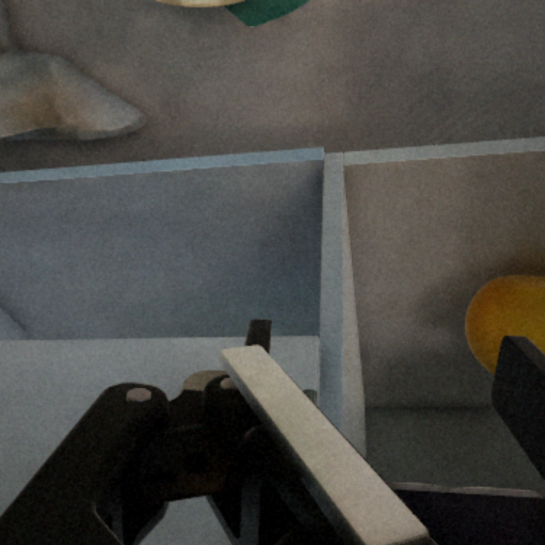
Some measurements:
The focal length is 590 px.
Relative to where the hand is now, is the spot at pixel <438, 249> left or right?
[1] right
[2] left
Answer: 1
Say the move that gets the fingers lined up with the spot at pixel <455, 71>.
[1] left 6 cm / up 8 cm
[2] right 6 cm / down 8 cm
[3] right 6 cm / up 8 cm
[4] left 6 cm / down 8 cm
Answer: 3
Are the gripper and the spot at pixel <366, 19> aligned to within 5 cm?
[1] No
[2] Yes
Answer: 1
